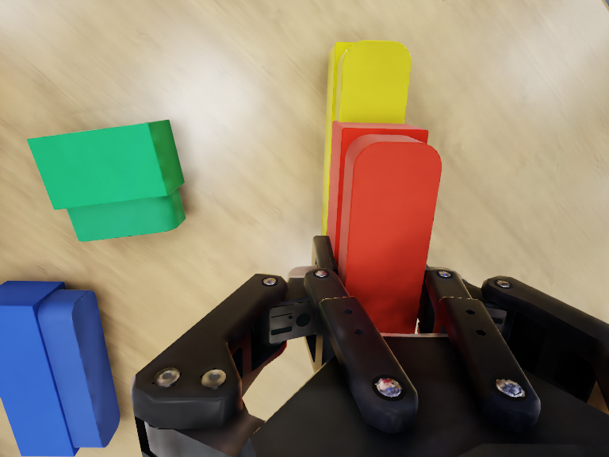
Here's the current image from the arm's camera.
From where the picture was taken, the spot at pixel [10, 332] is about 21.9 cm away.
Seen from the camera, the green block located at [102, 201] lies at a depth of 19.0 cm.
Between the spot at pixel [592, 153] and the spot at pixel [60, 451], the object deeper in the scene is the spot at pixel [60, 451].
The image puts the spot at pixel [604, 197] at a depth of 22.6 cm.
